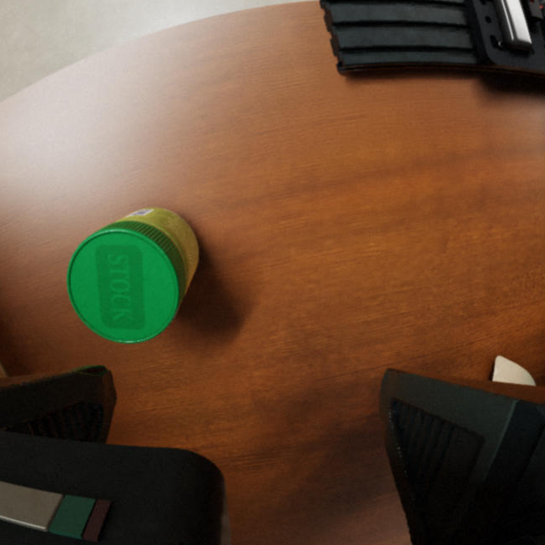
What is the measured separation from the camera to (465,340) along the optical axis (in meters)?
0.300

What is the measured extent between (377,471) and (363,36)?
0.422m

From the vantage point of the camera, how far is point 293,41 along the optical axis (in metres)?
0.215

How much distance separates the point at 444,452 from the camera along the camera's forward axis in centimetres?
7.3

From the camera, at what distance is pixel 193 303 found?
0.269 metres

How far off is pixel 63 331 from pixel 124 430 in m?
0.118

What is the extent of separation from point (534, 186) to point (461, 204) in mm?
90

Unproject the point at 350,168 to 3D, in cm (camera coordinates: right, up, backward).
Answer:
(5.7, 7.7, -24.6)

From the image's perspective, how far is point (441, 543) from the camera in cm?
5.9

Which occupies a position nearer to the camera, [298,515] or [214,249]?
[214,249]

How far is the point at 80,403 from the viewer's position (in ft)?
0.301

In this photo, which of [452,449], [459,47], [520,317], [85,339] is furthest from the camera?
[520,317]

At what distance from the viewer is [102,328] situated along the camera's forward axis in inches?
7.10

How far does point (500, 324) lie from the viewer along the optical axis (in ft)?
0.979

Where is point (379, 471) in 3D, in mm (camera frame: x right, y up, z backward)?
(127, -228, -348)

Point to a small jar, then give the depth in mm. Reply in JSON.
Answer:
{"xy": [185, 239], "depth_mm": 215}

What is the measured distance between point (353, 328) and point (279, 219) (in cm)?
11.0

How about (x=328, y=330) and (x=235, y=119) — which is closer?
(x=235, y=119)
